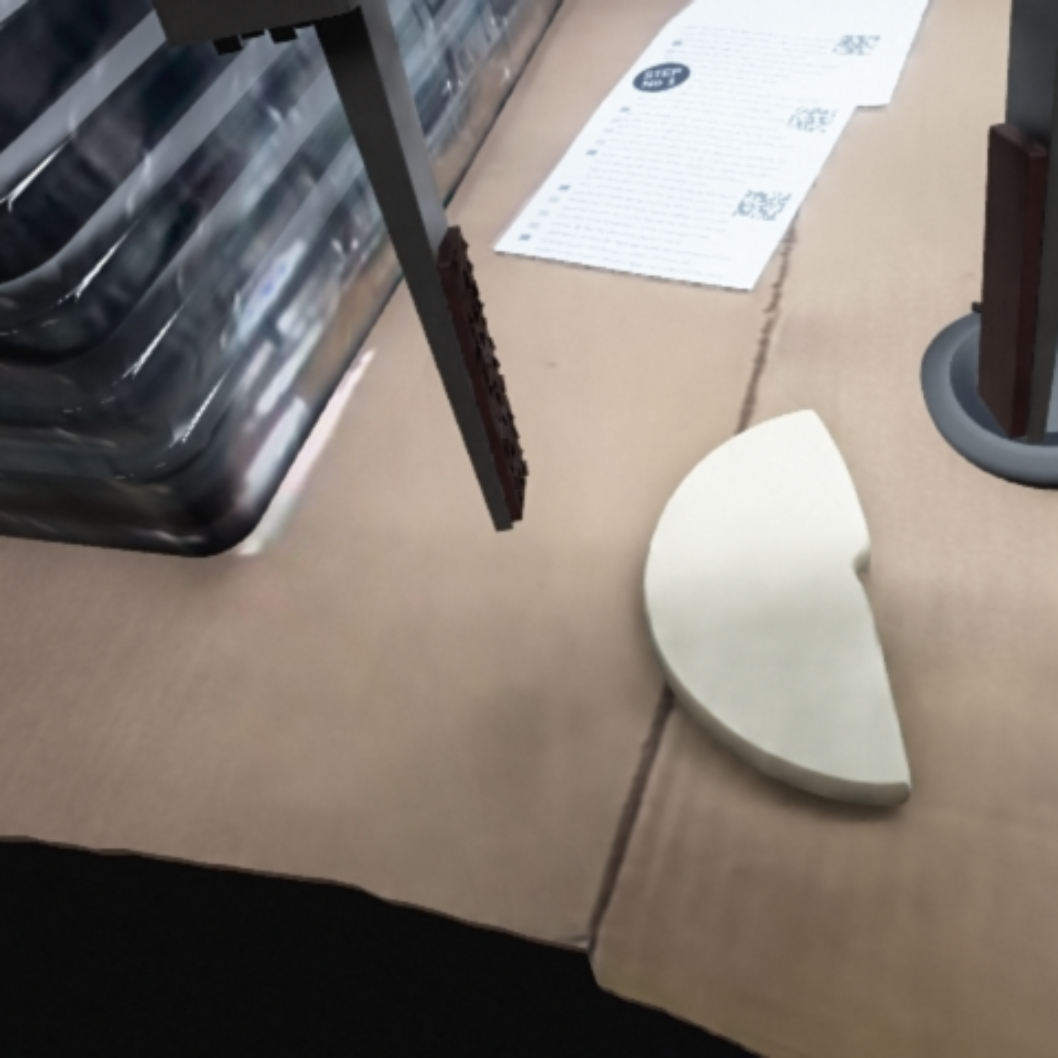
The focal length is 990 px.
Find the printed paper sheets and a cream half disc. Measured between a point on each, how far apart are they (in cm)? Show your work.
Printed paper sheets: at (719, 124), depth ~ 35.9 cm
Cream half disc: at (770, 583), depth ~ 22.3 cm
Offset across the image ~ 15.9 cm
Depth offset = 35.9 - 22.3 = 13.6 cm
Distance = sqrt(offset across the image**2 + depth offset**2) = sqrt(15.9**2 + 13.6**2) = 20.9 cm
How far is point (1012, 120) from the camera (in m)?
0.170
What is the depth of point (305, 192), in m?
0.277
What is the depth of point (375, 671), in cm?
24.1
